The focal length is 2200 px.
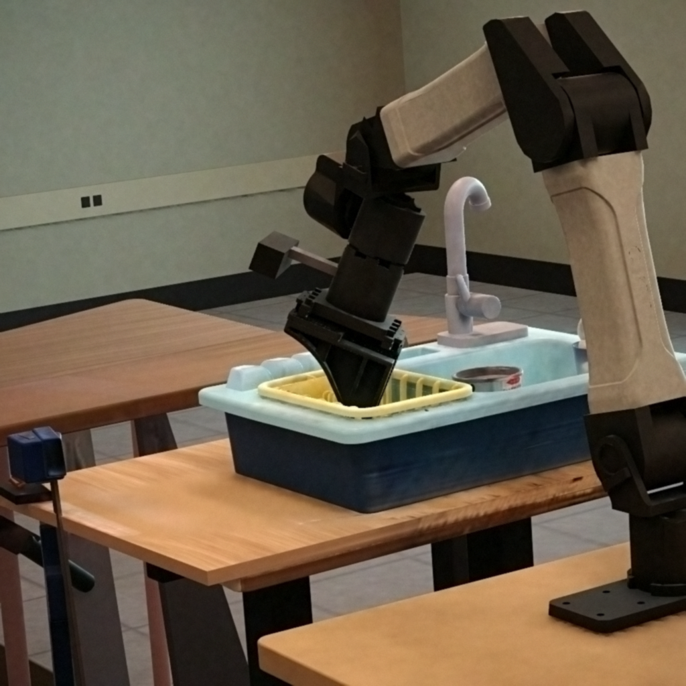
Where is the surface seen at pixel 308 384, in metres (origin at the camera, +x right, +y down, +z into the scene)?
(-0.032, 0.039, 2.042)

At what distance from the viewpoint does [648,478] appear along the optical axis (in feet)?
5.477

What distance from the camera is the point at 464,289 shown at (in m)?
2.166

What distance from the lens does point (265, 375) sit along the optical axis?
2060 mm

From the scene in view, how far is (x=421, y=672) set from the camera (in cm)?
157.8

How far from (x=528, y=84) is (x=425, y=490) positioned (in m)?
0.415

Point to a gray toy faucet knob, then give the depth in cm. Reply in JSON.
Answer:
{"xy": [479, 301], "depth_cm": 215.5}

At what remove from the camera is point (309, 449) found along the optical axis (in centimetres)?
194.9

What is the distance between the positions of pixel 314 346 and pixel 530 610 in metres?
0.359

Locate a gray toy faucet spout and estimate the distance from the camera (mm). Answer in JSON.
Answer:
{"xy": [456, 246], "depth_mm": 2180}

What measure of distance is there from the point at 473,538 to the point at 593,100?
0.695 m

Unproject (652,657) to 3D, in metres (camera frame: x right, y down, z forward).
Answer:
(0.222, 0.226, 1.576)

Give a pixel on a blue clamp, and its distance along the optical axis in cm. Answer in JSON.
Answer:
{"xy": [26, 461], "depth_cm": 195.8}

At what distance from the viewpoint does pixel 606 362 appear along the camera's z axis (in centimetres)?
169.0

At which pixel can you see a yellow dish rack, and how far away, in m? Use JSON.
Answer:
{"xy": [322, 398], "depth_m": 2.037}

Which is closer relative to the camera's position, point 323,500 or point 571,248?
point 571,248

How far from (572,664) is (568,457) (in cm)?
46.4

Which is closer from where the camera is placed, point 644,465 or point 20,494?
point 644,465

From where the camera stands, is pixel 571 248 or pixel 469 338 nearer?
pixel 571 248

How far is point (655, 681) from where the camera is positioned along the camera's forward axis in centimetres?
152.6

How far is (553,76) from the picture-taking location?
168.8 cm
